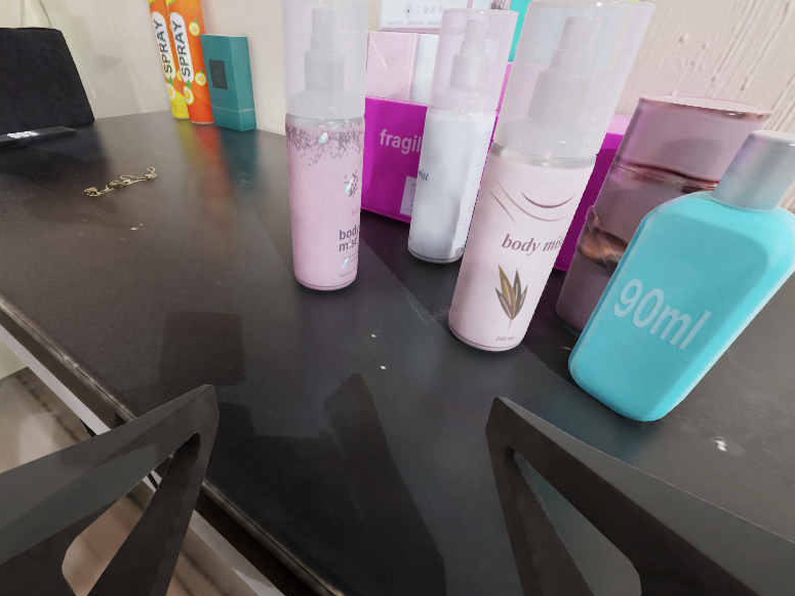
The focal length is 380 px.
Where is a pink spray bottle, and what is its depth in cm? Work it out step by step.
Location: (312, 143)
Endpoints: (320, 290), (325, 119)
Apparent size = √((325 - 320)² + (290 - 119)²) = 171 px
Real size ≈ 11.6 cm
Distance from the camera = focal length × real size / apparent size = 380 × 11.6 / 171 = 25.8 cm
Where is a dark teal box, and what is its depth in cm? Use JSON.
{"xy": [232, 51], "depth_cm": 65.7}
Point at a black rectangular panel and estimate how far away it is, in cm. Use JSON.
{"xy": [16, 96], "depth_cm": 63.3}
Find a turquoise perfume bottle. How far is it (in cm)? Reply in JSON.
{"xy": [658, 317], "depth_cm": 18.2}
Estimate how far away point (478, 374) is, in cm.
23.8
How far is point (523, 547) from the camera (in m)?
0.095
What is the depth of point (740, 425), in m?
0.214
